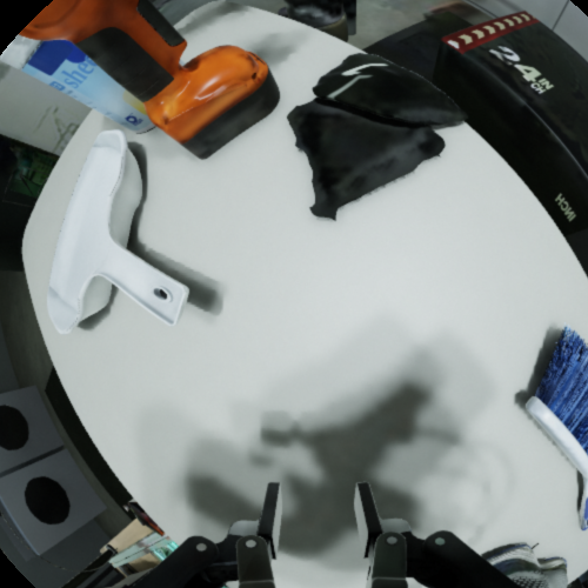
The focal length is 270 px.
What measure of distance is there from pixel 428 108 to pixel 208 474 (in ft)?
1.310

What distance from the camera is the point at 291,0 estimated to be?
0.212m

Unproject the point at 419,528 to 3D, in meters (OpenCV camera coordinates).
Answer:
(0.120, 0.232, 0.179)

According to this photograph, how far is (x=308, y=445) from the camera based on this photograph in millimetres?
209

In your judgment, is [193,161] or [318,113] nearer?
[318,113]

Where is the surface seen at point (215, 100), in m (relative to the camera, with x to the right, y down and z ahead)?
(-0.064, -0.153, 0.174)

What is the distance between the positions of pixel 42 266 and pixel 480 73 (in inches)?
45.62

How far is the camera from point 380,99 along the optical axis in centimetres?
16.8

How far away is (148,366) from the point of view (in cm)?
25.4

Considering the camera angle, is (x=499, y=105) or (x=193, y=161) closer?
(x=193, y=161)

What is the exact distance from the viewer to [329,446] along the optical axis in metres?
0.204

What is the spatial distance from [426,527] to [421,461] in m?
0.092

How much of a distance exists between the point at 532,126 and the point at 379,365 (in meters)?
0.864

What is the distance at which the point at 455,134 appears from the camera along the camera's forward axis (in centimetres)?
17.7

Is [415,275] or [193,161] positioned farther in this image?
[193,161]

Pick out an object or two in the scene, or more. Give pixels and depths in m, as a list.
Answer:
- white dustpan [98,227]: 0.276 m

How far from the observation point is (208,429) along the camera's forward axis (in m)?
0.235

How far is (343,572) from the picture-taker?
19.7 cm
